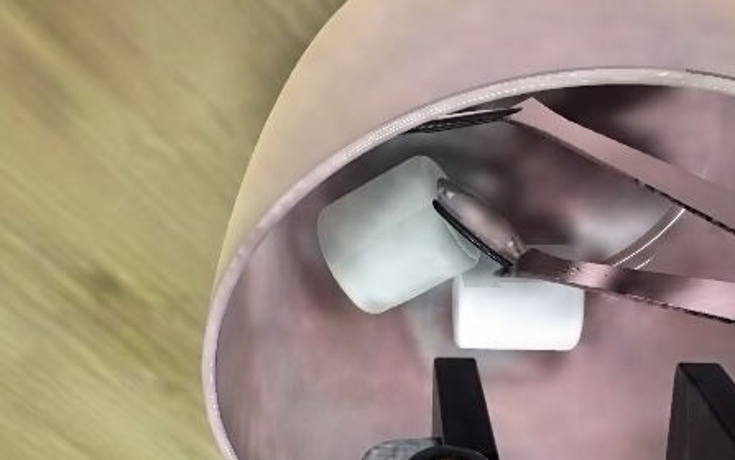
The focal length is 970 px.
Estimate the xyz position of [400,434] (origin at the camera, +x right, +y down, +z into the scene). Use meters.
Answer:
(0.008, 0.048, 0.227)

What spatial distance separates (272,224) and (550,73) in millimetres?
45

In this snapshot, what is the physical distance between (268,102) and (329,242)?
0.039m

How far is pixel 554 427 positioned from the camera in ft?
0.772

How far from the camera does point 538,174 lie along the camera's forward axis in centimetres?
23.3

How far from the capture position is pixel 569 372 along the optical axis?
24.6 cm

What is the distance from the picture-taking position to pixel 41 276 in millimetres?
267

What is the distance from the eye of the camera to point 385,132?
0.133 m

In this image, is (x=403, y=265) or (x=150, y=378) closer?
(x=403, y=265)

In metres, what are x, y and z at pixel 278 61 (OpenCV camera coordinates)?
(-0.021, -0.039, 0.227)

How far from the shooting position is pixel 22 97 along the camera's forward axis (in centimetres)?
23.4

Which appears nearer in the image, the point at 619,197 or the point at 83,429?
the point at 619,197

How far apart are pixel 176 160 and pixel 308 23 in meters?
0.050

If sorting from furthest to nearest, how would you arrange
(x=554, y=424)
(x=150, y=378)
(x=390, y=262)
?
(x=150, y=378), (x=554, y=424), (x=390, y=262)

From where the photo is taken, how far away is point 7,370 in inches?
11.40

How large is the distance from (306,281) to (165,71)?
0.195ft

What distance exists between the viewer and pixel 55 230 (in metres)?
0.258
